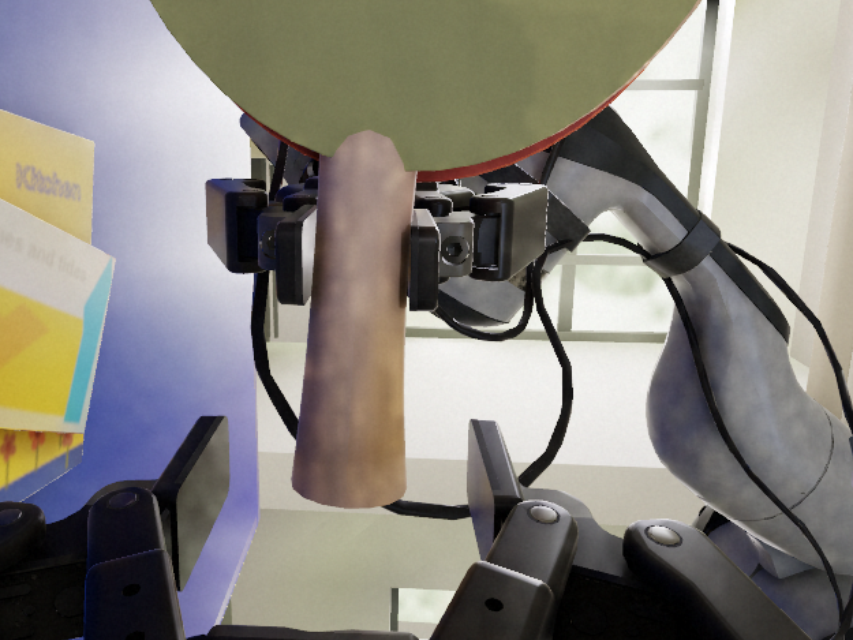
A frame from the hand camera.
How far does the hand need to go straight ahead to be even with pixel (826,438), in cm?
24.5 cm
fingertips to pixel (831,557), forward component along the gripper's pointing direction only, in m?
0.246 m
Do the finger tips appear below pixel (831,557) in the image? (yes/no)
no
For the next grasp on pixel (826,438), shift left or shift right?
right
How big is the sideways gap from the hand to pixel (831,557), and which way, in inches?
right: 12.5 in
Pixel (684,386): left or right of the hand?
right
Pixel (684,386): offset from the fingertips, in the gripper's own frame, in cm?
right: 21.8 cm, down: 8.8 cm and forward: 26.3 cm
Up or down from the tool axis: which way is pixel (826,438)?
down
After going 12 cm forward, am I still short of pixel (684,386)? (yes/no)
yes
